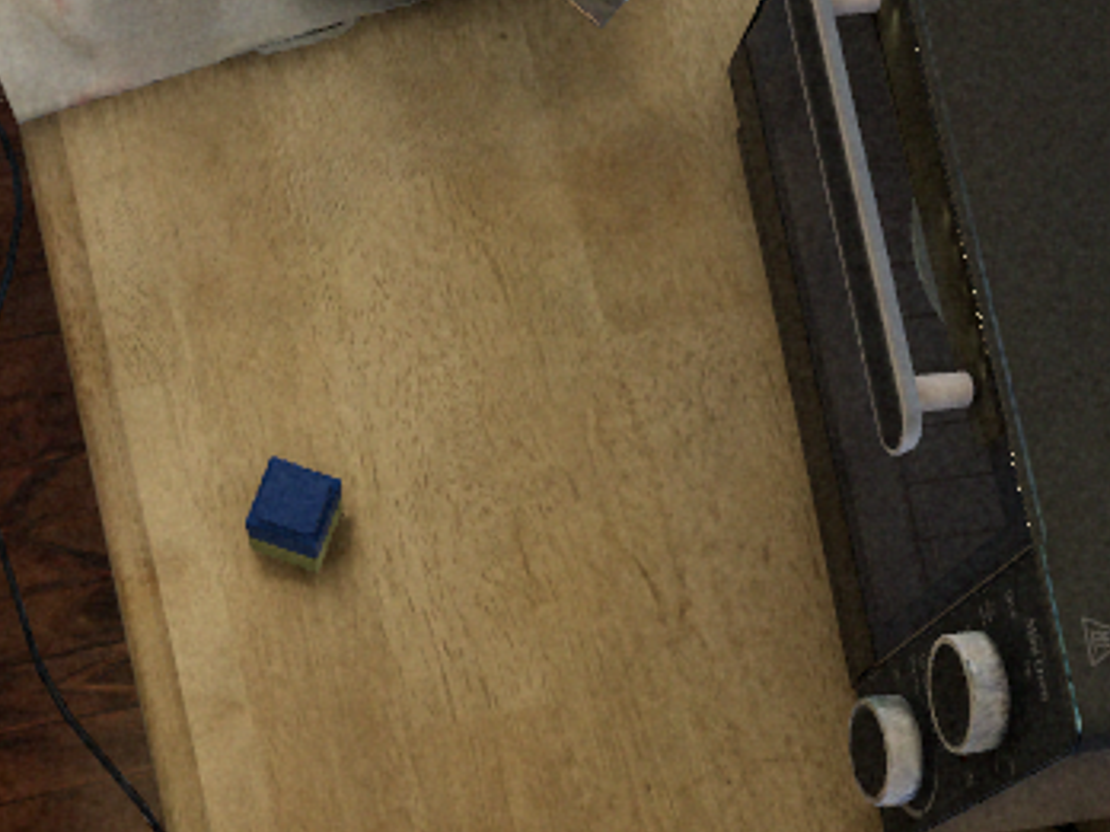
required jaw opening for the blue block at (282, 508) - 3 centimetres.
